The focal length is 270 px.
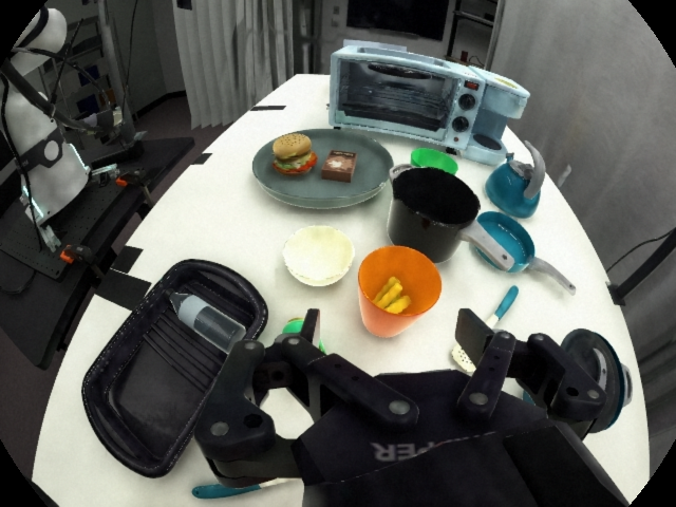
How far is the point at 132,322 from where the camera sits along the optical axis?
0.772 ft

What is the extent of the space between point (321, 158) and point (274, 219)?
7.21 inches

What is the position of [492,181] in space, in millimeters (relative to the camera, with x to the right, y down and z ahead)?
(301, -141, 443)

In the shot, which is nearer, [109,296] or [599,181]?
[109,296]

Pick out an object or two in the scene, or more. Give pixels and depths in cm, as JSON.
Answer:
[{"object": "light blue toaster oven", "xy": [373, 80], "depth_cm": 46.1}, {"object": "teal kettle", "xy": [501, 183], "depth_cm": 42.3}, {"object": "small clear bottle", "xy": [216, 320], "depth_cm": 24.1}, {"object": "pot", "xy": [419, 207], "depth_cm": 40.1}, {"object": "orange cup", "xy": [374, 277], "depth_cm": 28.0}]

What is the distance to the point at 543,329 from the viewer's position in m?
0.281

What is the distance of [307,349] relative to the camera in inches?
4.07

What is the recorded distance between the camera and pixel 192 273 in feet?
0.982

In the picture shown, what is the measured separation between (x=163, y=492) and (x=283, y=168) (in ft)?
1.609

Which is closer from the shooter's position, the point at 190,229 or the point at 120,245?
the point at 190,229

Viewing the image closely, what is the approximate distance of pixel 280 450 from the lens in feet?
0.199

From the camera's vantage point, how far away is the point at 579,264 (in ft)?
1.186

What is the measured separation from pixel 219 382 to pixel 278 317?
21.5 centimetres

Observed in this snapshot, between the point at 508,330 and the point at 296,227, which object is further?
the point at 296,227

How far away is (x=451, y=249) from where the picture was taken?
0.319 m

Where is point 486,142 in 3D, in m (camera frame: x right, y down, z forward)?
(0.367, -0.276, 0.547)

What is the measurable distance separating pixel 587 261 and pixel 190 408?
688 mm

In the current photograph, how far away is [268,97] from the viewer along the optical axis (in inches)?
31.33
